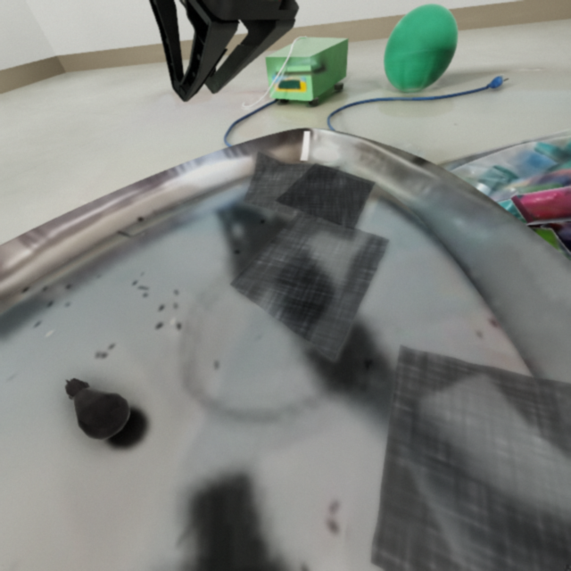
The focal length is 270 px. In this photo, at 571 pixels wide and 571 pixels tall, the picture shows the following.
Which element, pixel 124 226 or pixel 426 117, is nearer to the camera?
pixel 124 226

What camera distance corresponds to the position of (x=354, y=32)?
1.528 meters

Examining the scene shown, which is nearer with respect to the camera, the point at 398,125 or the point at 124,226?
the point at 124,226

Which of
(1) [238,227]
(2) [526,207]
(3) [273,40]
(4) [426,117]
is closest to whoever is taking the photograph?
(1) [238,227]

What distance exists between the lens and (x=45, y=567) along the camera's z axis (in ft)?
0.187

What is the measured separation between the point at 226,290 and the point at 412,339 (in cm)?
7.1

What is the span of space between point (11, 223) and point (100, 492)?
2.123 feet

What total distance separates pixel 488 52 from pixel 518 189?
1.174 meters

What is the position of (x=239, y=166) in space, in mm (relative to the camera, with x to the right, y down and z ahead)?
(-30, -79, 175)

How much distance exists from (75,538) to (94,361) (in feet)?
0.155

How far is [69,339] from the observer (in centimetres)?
9.8

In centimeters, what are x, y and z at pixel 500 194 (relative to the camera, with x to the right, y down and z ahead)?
(28.0, -11.9, 34.5)

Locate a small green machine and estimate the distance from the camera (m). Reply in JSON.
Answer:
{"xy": [325, 71], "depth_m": 0.803}

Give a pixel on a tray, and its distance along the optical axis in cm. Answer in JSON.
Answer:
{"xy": [462, 160], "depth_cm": 39.1}

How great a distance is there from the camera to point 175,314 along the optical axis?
10.2 cm

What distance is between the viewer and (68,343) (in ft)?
0.318

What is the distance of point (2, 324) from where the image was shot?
0.348 ft

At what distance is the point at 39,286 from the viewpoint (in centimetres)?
12.0

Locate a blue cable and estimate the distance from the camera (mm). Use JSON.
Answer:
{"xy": [501, 78], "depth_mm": 725}

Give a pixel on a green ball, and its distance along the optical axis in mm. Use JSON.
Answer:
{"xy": [422, 52], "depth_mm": 667}

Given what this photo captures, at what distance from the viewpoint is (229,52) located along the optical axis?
166.7 cm
